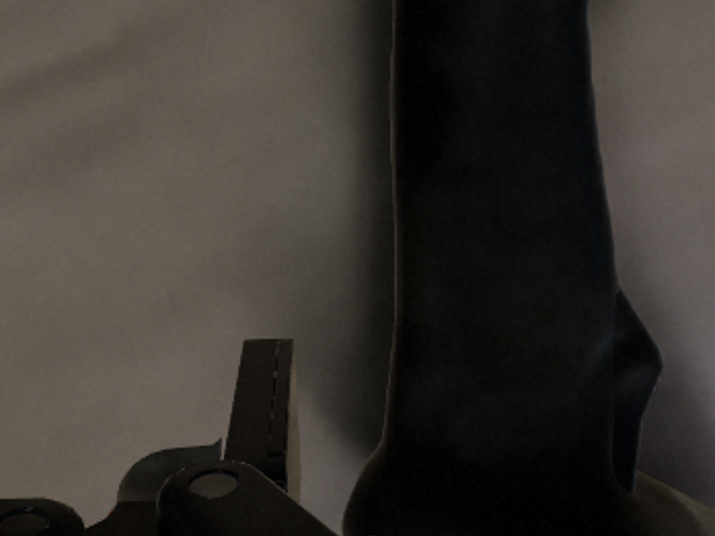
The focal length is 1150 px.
Say how far the tool tip is from the black barcode scanner at (x=508, y=463). Give it in centimetres.
=> 4.3 cm
I need to point straight at the surface at (x=58, y=424). How much left/right, how much up/down (centimetres)?
=> left: 9.1 cm, then down: 4.8 cm
In 3D, how far are the fingertips from the surface at (x=603, y=270) (centimetres)?
=> 4.4 cm
